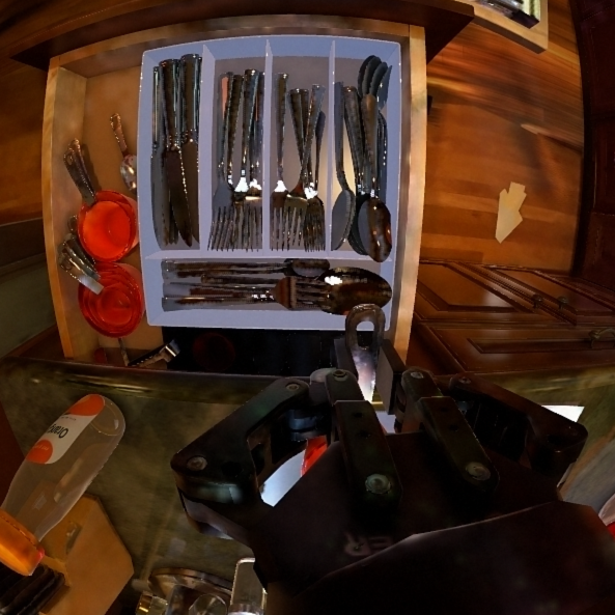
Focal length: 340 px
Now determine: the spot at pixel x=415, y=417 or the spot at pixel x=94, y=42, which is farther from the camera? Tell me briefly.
I think the spot at pixel x=94, y=42.
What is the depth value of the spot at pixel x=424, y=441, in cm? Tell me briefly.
About 9.1 cm from the camera.
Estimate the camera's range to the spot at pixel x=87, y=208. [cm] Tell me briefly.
34.1 cm or so.
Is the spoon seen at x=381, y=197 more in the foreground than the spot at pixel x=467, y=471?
No.
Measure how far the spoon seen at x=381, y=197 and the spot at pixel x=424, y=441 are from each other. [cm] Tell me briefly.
They're about 31.7 cm apart.
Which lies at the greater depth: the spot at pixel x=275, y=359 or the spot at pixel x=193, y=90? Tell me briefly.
Farther: the spot at pixel x=275, y=359
